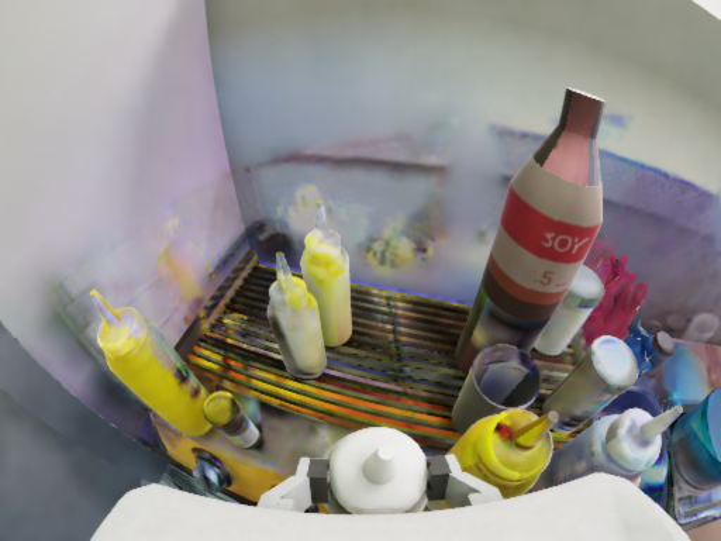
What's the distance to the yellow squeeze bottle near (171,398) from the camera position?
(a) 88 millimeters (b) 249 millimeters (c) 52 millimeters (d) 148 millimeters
b
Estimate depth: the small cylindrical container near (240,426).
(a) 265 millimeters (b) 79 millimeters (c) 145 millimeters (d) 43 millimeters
a
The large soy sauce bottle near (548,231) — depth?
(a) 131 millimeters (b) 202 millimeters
b
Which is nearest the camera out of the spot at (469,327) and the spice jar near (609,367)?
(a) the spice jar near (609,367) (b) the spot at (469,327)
a
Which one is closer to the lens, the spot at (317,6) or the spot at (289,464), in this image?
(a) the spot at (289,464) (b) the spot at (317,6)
a
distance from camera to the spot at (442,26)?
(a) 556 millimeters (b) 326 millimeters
b
